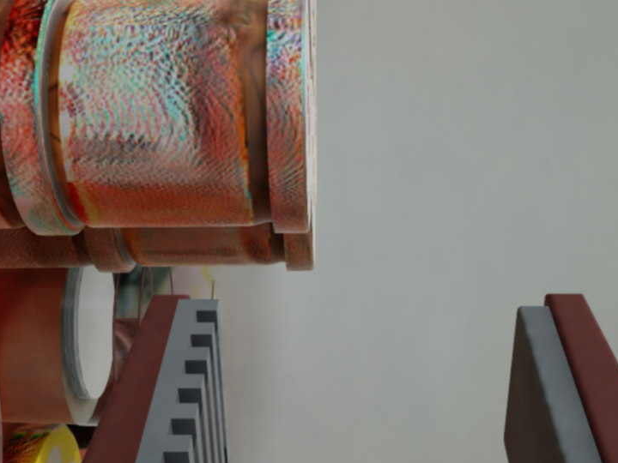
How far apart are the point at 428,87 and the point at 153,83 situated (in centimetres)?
42.1

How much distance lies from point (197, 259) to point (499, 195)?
340 millimetres

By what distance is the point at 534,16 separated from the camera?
0.692 m

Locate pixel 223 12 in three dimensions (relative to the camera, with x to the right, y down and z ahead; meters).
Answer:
(-0.028, -0.072, 0.315)

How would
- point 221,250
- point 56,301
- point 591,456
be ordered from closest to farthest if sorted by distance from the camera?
point 591,456 → point 221,250 → point 56,301

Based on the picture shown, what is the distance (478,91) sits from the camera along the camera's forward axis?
697 millimetres

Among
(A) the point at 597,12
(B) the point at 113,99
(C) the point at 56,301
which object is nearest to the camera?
(B) the point at 113,99

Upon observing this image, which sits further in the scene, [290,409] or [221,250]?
[290,409]

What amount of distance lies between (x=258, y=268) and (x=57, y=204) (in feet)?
1.288

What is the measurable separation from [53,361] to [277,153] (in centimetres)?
21.6

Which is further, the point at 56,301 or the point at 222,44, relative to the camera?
the point at 56,301

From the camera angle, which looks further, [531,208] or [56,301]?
[531,208]

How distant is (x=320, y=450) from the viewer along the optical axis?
0.720 m

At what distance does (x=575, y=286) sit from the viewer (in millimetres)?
706

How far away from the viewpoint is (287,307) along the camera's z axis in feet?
2.336

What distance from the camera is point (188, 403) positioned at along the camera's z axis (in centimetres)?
8.2

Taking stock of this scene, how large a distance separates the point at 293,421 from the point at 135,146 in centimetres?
44.7

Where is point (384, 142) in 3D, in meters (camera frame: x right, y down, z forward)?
(0.055, -0.065, 0.701)

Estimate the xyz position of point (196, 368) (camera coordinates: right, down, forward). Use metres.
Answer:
(-0.010, 0.012, 0.088)

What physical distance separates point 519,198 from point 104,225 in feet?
1.410

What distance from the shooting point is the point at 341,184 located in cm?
70.4

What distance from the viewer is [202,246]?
41.2 centimetres

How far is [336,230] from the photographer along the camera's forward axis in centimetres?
70.7
